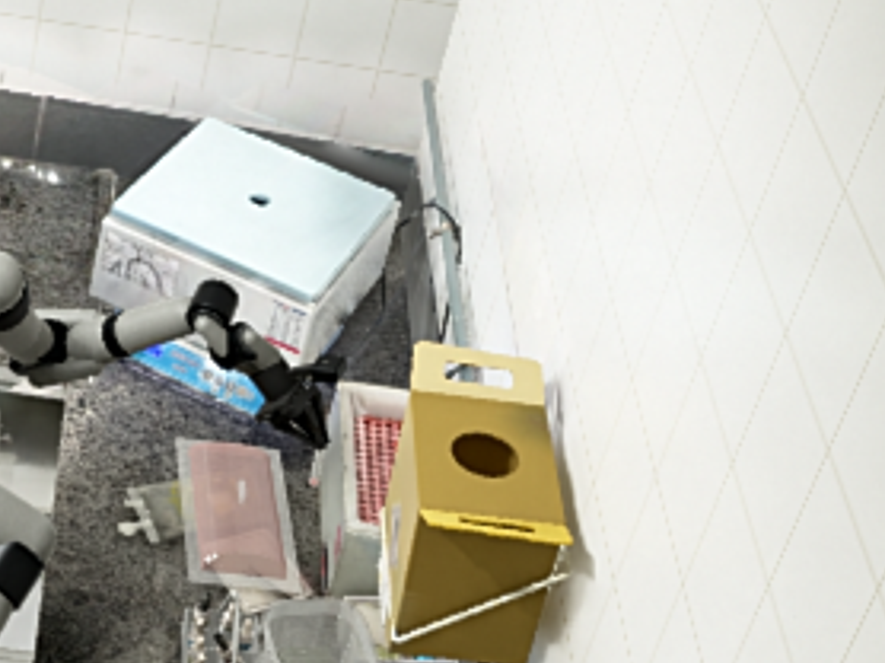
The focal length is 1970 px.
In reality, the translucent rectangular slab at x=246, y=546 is 17 centimeters wide.
